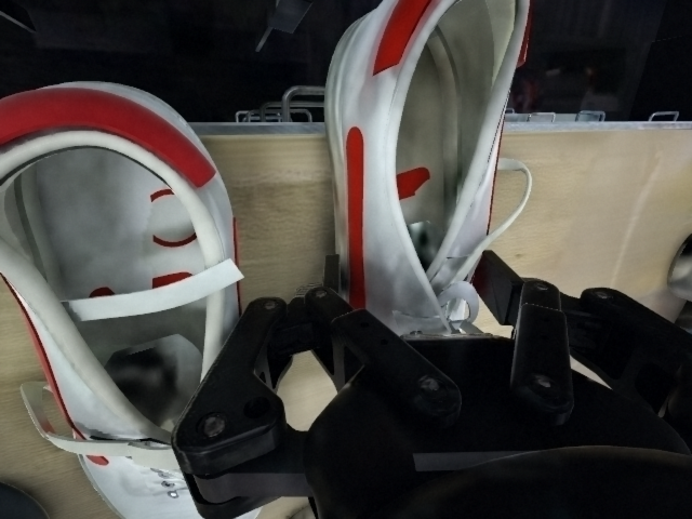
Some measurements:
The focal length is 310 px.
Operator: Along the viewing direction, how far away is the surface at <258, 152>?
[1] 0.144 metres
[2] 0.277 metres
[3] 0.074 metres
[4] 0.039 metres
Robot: 1
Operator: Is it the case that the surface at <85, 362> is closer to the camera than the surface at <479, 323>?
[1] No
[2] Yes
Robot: 2
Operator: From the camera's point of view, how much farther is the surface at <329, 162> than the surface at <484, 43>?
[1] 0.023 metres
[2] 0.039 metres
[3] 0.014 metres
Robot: 2
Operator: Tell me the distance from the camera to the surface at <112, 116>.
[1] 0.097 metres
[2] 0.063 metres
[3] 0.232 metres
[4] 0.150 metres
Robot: 2
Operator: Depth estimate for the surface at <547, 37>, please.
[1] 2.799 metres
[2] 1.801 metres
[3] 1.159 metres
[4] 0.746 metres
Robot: 3
